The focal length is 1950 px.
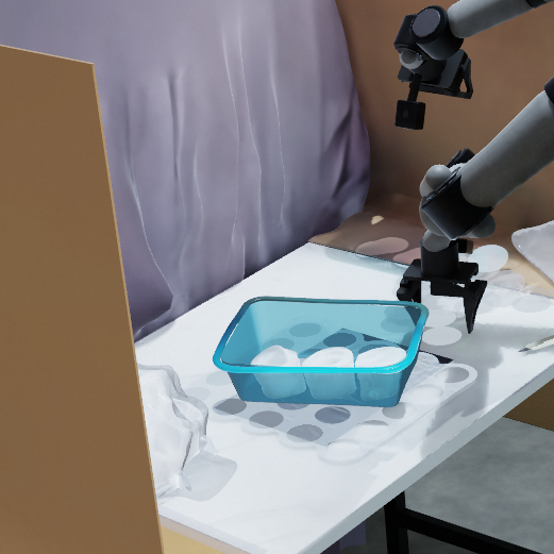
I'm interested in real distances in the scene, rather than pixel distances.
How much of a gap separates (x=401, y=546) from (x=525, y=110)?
136.7 cm

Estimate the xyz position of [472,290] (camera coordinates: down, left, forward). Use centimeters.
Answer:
(2.0, -29.0, 288.5)

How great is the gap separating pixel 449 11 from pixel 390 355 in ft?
1.68

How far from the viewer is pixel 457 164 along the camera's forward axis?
2.79m

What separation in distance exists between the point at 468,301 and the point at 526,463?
4.060ft

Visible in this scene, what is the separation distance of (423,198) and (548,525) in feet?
4.54

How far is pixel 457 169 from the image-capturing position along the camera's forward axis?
8.345ft

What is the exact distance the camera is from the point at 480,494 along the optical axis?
3.96m

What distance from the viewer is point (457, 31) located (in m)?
2.83

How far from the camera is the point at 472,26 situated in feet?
9.26

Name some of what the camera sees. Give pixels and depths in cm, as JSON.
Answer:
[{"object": "blue plastic basket", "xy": [358, 384], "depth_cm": 275.4}, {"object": "translucent plastic sheet", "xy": [219, 404], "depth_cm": 283.5}]

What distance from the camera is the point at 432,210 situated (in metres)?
2.54

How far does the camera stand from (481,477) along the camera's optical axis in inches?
158.08

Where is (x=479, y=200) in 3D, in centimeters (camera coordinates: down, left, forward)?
(-9.9, -26.1, 251.5)

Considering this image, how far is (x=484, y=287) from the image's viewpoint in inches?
115.03
